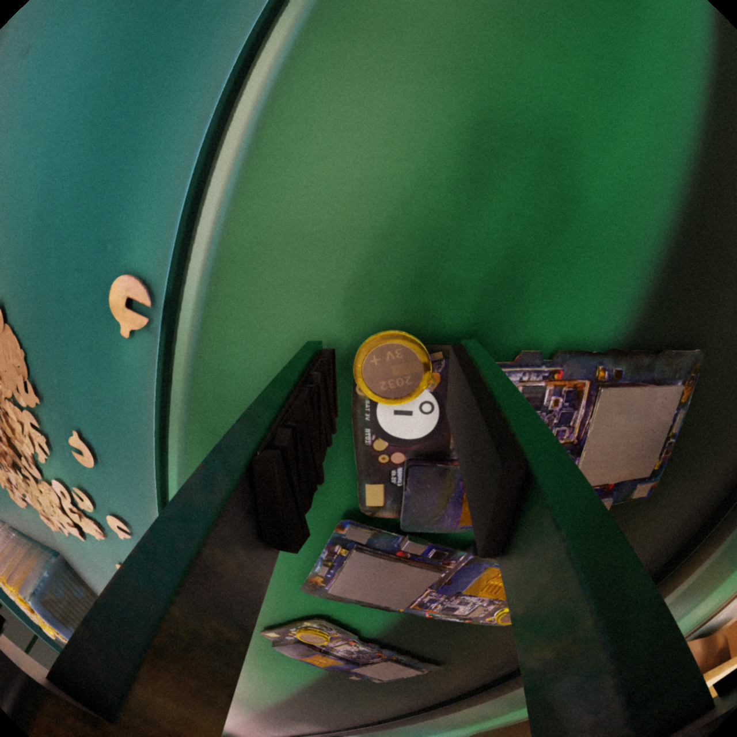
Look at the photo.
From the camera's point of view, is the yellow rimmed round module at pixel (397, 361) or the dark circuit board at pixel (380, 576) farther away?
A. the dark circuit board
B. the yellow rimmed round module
A
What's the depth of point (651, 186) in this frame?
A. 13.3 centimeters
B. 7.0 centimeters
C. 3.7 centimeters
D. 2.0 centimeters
B
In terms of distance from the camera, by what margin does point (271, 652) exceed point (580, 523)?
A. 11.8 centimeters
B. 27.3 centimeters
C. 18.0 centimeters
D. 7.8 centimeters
C
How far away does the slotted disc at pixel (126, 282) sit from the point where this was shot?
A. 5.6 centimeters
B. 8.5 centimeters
B
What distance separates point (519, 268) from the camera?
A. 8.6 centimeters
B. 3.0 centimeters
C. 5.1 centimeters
A
